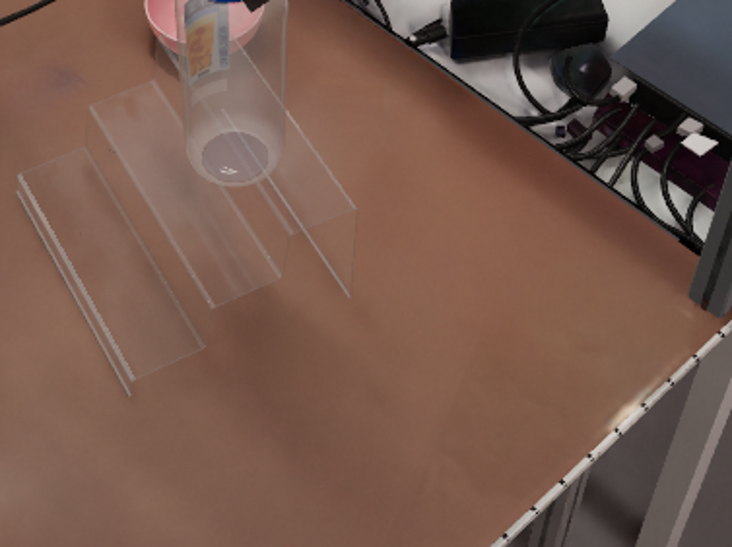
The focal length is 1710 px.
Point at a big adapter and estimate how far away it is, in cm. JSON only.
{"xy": [565, 26], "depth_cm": 190.4}
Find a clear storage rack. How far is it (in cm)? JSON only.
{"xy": [175, 233], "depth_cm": 165.7}
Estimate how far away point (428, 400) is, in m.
1.632
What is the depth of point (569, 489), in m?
2.119
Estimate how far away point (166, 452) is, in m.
1.604
